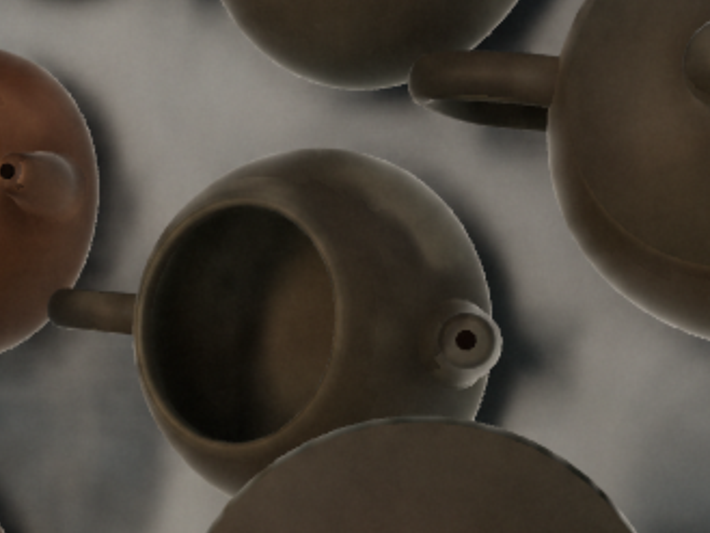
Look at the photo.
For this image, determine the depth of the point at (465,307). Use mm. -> 215 mm
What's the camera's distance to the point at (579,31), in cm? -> 20.1 cm
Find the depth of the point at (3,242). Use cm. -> 28.4 cm
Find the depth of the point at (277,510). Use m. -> 0.118 m
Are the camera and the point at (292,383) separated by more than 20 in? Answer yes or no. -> No
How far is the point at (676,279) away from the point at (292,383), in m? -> 0.108 m
